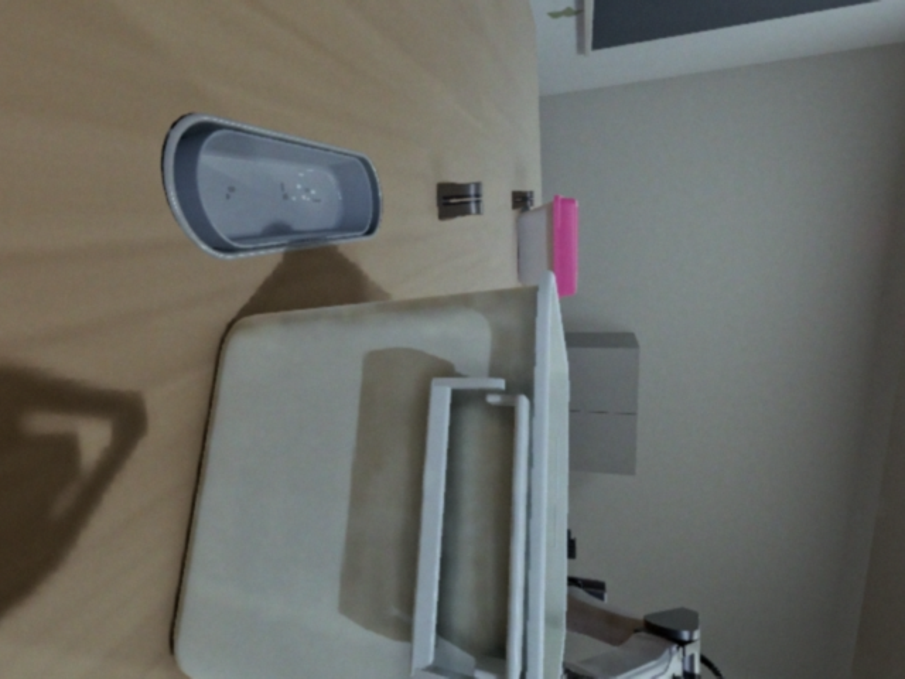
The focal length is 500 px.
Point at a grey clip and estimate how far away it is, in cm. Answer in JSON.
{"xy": [446, 211], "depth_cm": 55.5}
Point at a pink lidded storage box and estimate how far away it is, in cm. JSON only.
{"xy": [552, 244], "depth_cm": 117.4}
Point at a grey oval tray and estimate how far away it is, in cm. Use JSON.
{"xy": [296, 208], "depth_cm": 33.5}
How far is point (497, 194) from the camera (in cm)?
94.4
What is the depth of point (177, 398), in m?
0.203
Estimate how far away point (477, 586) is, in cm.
15.8
